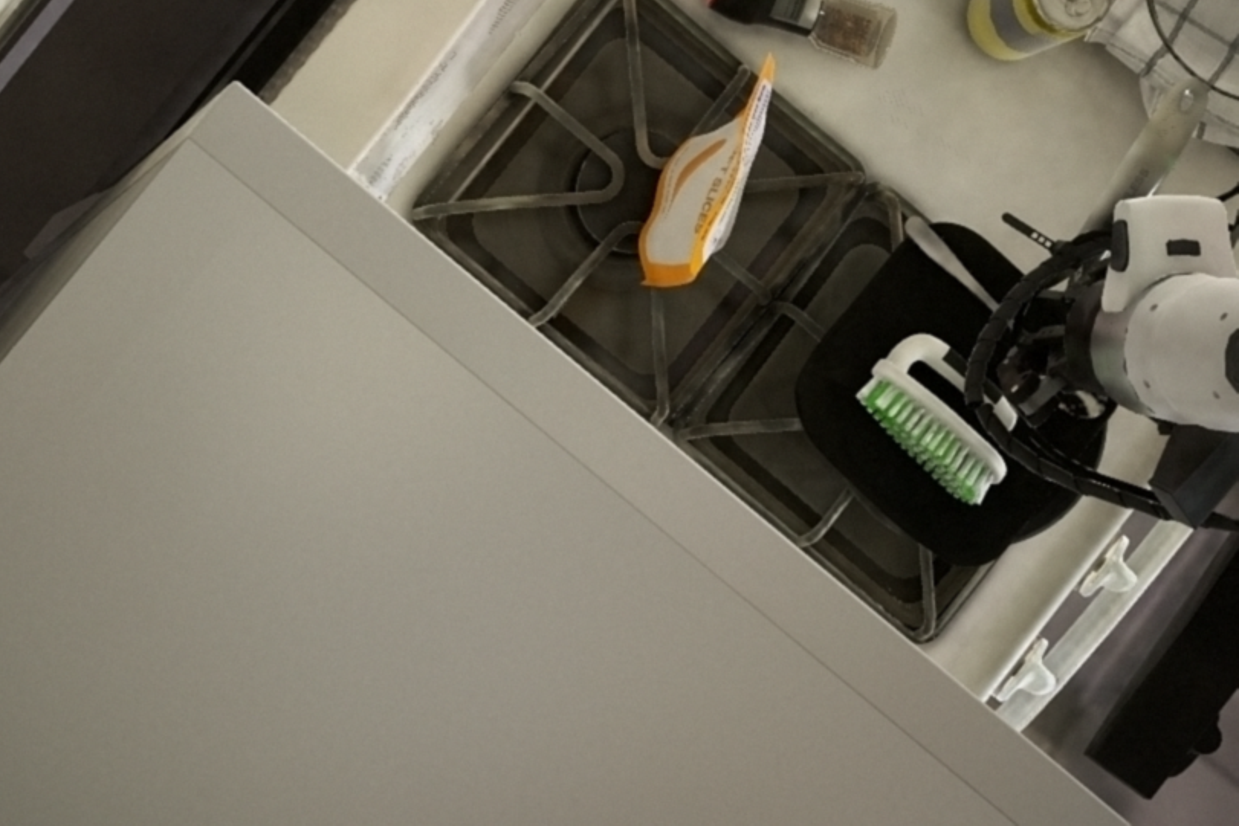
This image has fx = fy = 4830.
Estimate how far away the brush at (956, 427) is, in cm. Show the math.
True size ~ 10.4 cm
Edge pixels: (886, 357), (1005, 476)
Size in the image = sqrt((1005 - 886)**2 + (476 - 357)**2) = 168 px
Distance = focal length * true size / size in the image = 4830 * 10.4 / 168 = 299.0 cm
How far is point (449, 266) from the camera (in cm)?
245.9
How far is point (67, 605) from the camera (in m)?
2.417
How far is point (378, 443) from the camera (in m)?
2.448
